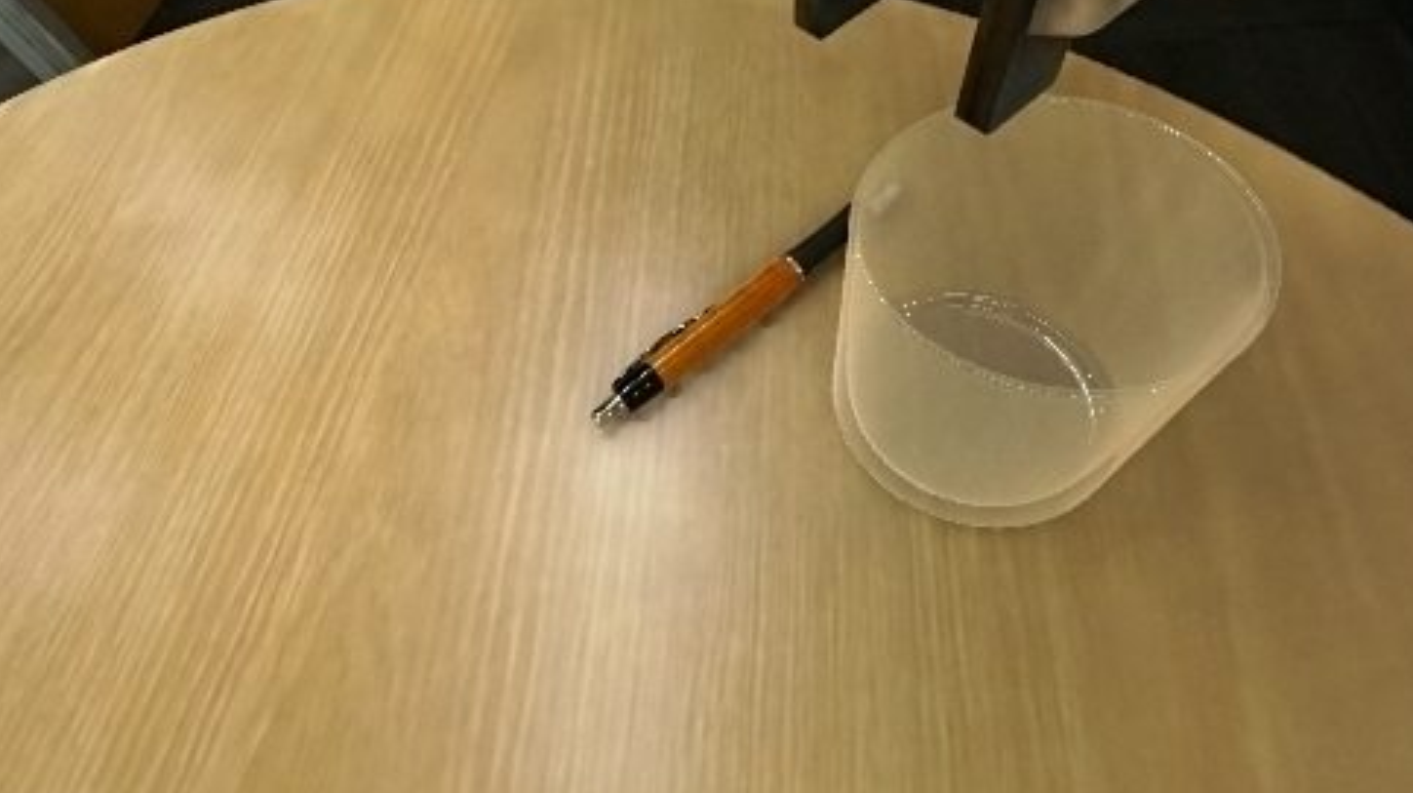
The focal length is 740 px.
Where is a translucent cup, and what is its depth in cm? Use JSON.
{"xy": [1028, 326], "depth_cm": 23.6}
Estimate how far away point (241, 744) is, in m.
0.220
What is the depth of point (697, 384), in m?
0.254
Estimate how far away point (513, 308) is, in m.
0.287
